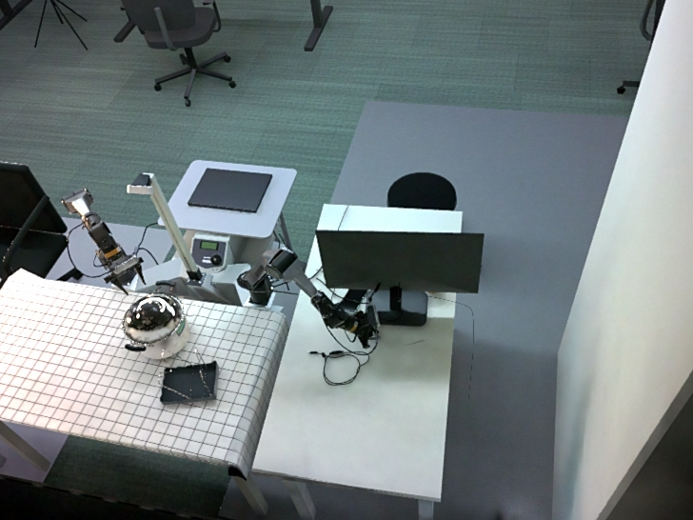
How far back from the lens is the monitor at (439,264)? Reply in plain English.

About 2.10 m.

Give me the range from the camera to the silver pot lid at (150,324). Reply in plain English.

2.19 m, roughly.

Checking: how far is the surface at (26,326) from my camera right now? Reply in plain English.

Approximately 2.45 m.

